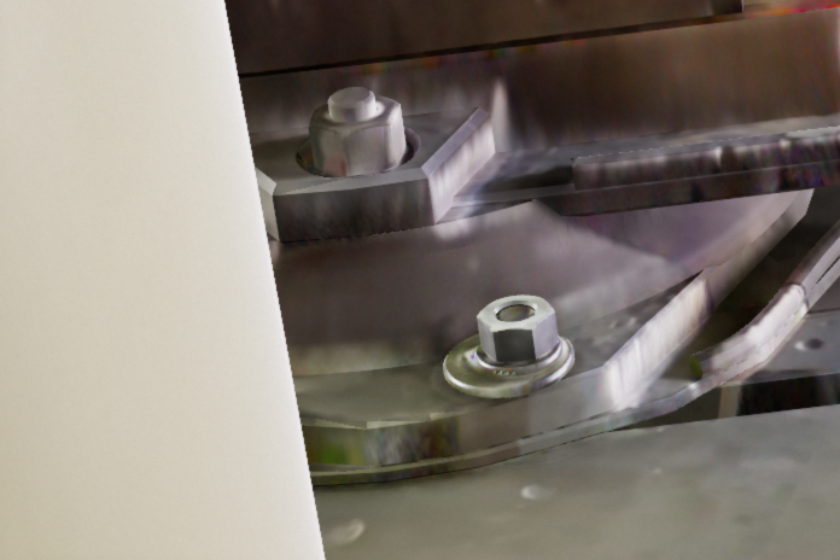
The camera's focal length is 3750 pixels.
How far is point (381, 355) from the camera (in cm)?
102.1
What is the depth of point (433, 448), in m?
1.001
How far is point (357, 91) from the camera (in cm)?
102.7
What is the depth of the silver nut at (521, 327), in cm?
101.0
